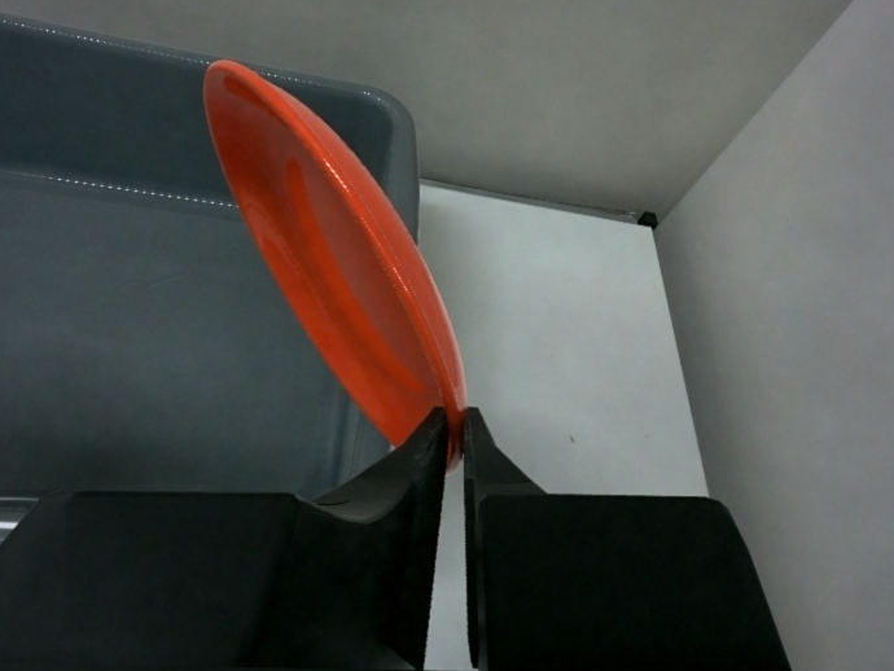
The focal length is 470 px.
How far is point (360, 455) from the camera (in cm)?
25.9
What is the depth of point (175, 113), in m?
0.404
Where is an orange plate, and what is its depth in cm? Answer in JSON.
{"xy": [391, 312], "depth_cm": 16.3}
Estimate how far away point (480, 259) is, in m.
0.537
